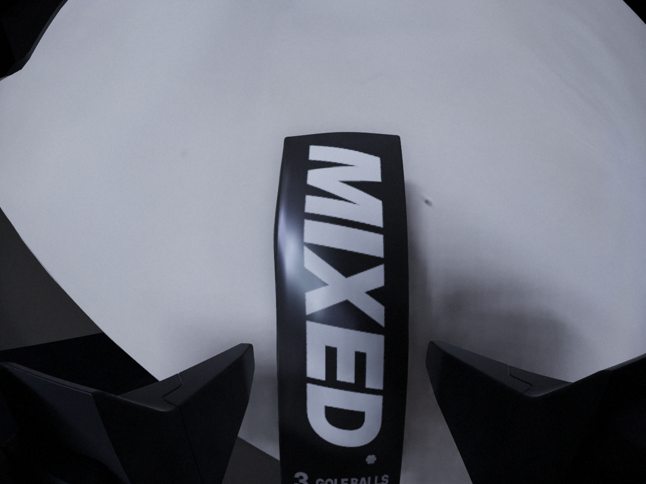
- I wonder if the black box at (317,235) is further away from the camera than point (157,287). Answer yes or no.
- No.
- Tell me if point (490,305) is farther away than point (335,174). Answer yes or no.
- Yes.
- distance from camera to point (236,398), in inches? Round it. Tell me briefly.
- From the viewpoint of this photo, point (236,398) is 3 in away.
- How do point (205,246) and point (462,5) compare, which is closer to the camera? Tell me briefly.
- Between point (205,246) and point (462,5), the lens is nearest to point (205,246).
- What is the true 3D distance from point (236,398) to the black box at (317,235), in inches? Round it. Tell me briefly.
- The black box at (317,235) lies at a distance from point (236,398) of about 2 in.
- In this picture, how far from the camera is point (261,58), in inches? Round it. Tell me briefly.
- The camera is separated from point (261,58) by 6 in.
